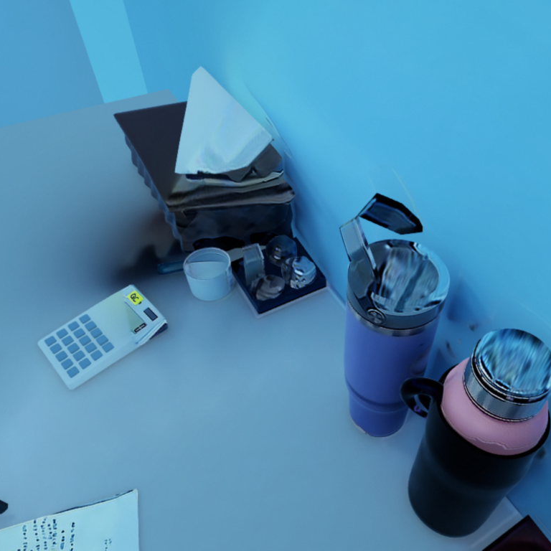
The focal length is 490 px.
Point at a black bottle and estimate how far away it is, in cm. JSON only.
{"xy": [463, 476], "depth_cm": 40.0}
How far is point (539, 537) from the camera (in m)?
0.494
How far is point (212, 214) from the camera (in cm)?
71.3
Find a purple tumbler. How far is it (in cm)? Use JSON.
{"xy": [387, 353], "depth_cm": 44.0}
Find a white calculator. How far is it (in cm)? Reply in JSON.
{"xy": [107, 326], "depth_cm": 65.5}
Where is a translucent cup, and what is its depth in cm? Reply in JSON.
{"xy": [204, 285], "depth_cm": 68.5}
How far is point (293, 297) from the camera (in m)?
0.713
